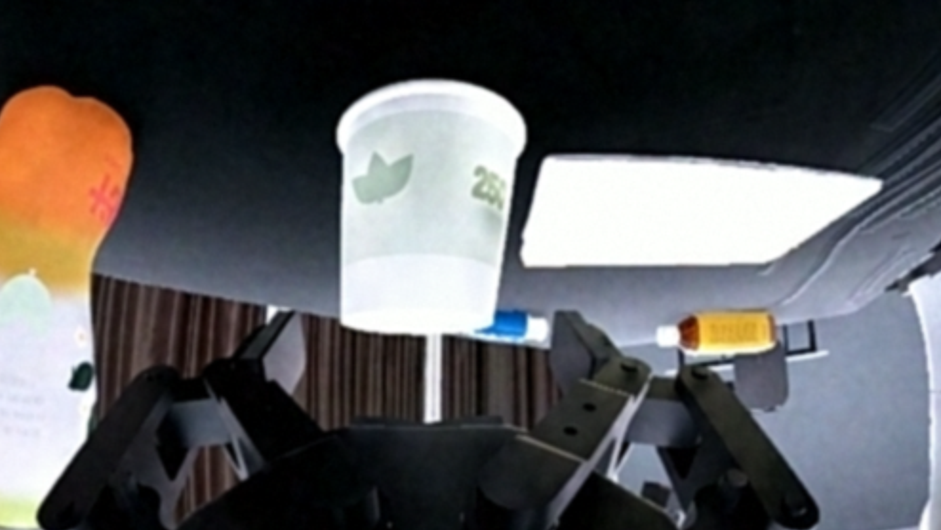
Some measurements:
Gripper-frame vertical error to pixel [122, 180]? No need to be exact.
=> 0.06 metres up
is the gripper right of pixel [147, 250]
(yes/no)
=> Yes
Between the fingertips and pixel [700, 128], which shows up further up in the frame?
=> Pixel [700, 128]
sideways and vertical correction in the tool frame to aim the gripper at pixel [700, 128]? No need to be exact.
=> 0.11 metres right, then 0.08 metres up
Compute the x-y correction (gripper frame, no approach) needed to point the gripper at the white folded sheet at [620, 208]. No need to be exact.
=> 0.10 metres right, then 0.03 metres up
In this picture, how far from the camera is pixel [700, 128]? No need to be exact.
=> Approximately 0.15 metres
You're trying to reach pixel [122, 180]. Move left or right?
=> Left
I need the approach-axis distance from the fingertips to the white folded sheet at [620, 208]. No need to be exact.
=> Approximately 0.08 metres
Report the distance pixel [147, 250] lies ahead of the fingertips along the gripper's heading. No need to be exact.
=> Approximately 0.15 metres
